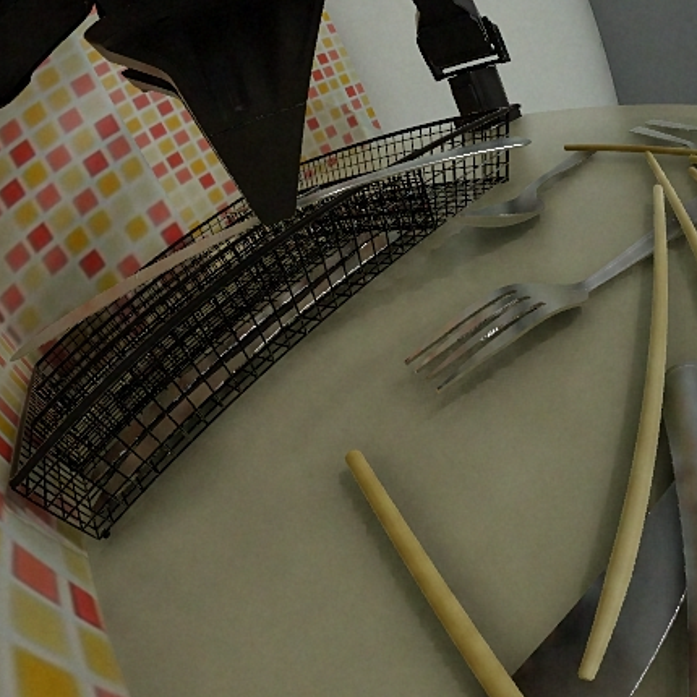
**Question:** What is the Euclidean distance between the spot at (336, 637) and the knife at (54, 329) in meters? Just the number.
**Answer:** 0.129

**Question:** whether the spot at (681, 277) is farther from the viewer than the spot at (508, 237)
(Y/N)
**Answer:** N.

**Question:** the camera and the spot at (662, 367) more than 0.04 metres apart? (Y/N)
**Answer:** Y.

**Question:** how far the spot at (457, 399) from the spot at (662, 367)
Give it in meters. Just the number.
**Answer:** 0.057

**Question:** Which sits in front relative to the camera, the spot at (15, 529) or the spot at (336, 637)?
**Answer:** spot at (336, 637)

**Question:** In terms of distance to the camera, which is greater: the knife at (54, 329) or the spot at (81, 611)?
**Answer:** knife at (54, 329)

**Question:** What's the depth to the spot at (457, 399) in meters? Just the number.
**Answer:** 0.120

